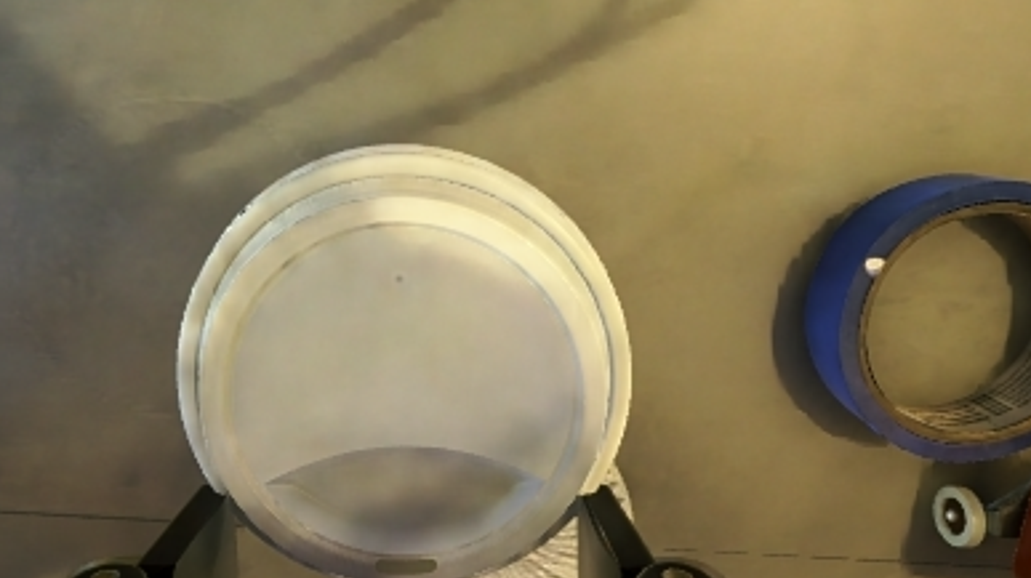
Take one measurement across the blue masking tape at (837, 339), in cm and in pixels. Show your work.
Physical size ~ 9.6 cm
Edge pixels: (968, 173), (968, 460)
Size in the image = 460 - 173 = 287 px
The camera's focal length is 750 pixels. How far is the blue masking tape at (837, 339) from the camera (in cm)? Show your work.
Depth = focal length * physical size / size in the image = 750 * 9.6 / 287 = 25.1 cm
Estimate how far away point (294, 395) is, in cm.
13.8
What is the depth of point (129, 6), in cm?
24.7
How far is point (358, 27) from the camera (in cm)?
24.8
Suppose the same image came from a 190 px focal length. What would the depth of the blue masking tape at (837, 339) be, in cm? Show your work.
Depth = focal length * physical size / size in the image = 190 * 9.6 / 287 = 6.4 cm
